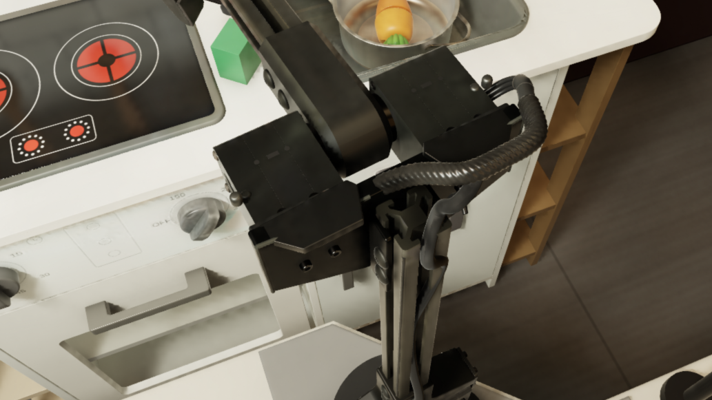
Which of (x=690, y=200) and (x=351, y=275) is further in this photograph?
(x=690, y=200)

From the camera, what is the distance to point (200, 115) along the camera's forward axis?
1.918ft

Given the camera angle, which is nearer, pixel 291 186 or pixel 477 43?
pixel 291 186

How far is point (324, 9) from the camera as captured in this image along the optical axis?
0.723 meters

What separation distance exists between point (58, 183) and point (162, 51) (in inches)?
5.89

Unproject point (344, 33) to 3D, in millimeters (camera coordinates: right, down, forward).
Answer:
(-11, -161, 663)

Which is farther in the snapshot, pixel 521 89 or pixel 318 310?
pixel 318 310

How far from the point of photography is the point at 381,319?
323 mm

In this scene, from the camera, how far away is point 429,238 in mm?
231

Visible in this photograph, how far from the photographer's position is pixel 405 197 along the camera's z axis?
24.7cm

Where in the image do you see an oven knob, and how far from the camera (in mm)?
(199, 228), 605 mm

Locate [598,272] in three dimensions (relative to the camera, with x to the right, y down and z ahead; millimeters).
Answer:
(392, 117, 1098)

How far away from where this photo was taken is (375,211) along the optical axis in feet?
0.783

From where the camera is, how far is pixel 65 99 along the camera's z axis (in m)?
0.599

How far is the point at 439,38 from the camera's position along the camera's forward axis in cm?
64.8

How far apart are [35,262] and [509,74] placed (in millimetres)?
437

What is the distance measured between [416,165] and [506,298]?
90.1cm

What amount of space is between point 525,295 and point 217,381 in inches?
24.43
